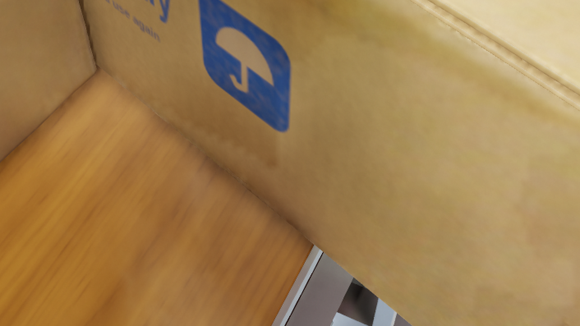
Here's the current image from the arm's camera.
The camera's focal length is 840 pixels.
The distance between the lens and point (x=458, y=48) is 9 inches.
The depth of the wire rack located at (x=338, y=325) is 48 inches.
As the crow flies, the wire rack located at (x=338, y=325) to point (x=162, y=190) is 34 inches.
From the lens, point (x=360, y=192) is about 13 inches away.
